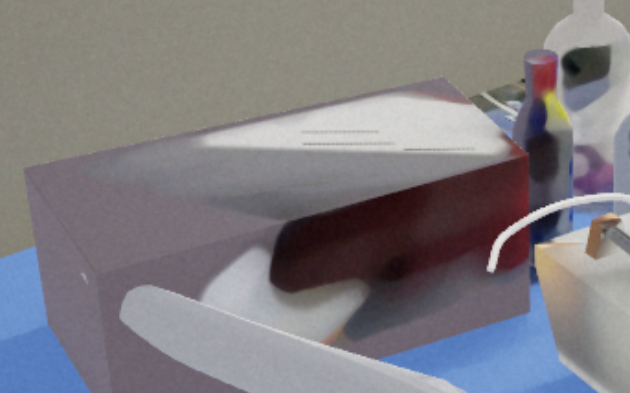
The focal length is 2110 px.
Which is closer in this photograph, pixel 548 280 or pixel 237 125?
pixel 548 280

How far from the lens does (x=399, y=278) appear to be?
4.735 feet

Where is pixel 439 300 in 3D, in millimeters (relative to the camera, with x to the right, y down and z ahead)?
(87, 72, 1467)

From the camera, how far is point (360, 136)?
1.475m

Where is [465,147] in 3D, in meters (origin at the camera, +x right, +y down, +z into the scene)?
(0.104, -0.033, 1.453)

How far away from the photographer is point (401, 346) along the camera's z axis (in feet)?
4.829

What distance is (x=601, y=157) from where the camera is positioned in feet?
5.289

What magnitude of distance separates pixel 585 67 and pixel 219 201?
1.066 feet

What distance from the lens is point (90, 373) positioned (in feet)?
4.720

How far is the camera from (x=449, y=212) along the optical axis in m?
1.434

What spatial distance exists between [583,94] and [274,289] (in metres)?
0.322

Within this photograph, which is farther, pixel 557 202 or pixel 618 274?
pixel 557 202

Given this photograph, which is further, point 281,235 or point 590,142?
point 590,142

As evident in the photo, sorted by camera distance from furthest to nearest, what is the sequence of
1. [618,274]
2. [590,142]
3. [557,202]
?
1. [590,142]
2. [557,202]
3. [618,274]

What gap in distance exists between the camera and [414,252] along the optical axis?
1438 mm

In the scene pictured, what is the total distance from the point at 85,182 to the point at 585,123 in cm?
39.4

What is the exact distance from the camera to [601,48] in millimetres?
1571

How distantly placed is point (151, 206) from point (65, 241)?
62 mm

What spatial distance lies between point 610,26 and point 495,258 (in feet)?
0.811

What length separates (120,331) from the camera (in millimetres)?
1370

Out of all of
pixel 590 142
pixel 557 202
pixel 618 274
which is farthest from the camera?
pixel 590 142

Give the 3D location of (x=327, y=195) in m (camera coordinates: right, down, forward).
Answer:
(0.009, -0.001, 1.409)

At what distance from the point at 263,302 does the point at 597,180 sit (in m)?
0.342
